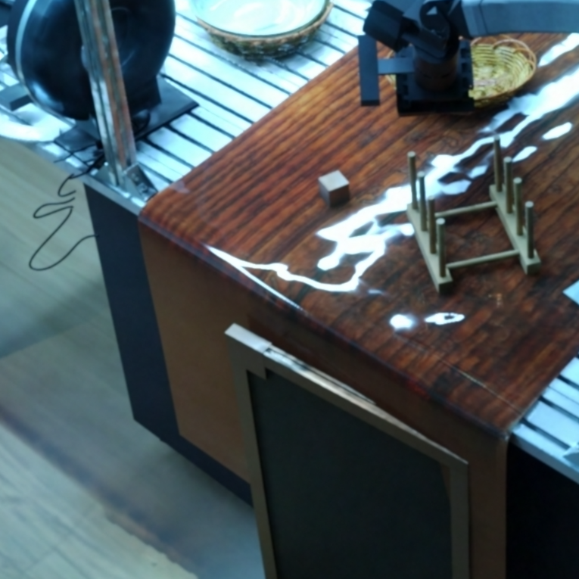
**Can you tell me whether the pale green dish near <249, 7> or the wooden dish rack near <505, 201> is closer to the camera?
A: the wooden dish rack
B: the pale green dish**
A: the wooden dish rack

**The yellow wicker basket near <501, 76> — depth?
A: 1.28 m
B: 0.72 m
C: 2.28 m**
C: 2.28 m

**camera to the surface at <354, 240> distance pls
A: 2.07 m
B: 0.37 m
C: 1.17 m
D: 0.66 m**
A: 2.07 m

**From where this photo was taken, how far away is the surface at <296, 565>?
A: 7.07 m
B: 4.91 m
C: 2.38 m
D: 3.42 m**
C: 2.38 m

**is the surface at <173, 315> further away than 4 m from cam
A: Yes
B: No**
B: No

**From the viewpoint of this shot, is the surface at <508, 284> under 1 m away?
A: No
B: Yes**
A: No

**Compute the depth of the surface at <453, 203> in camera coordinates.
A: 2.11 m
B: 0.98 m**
A: 2.11 m

